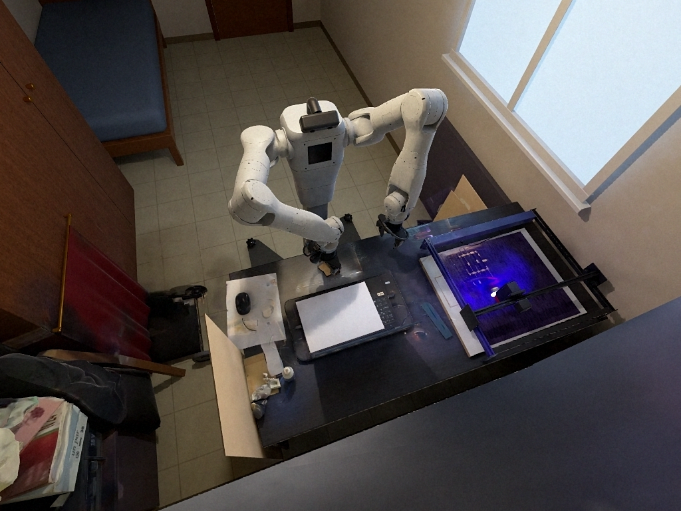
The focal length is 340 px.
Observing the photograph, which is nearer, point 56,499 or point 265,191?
point 265,191

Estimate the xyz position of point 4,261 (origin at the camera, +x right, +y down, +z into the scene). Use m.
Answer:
(-1.141, 0.021, 1.142)

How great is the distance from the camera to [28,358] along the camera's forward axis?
117.3 cm

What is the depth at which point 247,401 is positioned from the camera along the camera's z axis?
1123 mm

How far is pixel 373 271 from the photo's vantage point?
146.7 centimetres

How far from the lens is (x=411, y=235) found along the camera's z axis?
62.02 inches

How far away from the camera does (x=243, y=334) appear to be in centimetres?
129.3

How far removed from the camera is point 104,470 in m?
1.317

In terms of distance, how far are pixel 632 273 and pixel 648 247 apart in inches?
4.77

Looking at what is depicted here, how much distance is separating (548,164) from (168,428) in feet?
7.452

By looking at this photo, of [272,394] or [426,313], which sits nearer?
[272,394]

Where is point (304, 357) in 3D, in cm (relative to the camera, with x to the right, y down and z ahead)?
(-13.1, 37.6, 123.9)

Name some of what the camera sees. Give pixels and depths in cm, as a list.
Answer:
- white paper sheet [264,287]: 140.1 cm
- flat tan board [253,366]: 123.3 cm
- black laptop [378,300]: 135.8 cm
- dark red cloth [99,301]: 157.6 cm
- laptop riser board [400,308]: 135.8 cm
- dark teal strip [445,329]: 133.6 cm

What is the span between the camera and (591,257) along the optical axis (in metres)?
1.436

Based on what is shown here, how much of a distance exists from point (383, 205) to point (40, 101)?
82.18 inches

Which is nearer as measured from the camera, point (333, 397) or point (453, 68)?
point (333, 397)

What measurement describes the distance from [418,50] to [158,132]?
6.374ft

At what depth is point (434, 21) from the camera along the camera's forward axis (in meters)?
2.022
